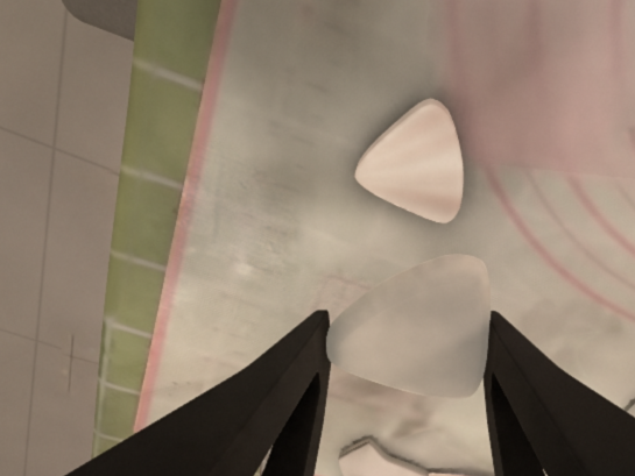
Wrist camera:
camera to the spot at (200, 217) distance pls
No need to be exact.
19 cm.
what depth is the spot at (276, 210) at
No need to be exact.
19 cm.
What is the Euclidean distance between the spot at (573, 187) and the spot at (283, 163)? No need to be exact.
11 cm.
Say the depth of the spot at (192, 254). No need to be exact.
20 cm.
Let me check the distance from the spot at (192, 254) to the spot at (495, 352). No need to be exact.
14 cm.
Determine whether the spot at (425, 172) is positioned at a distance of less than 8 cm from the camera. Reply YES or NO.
NO.
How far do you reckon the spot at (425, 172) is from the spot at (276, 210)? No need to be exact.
6 cm.
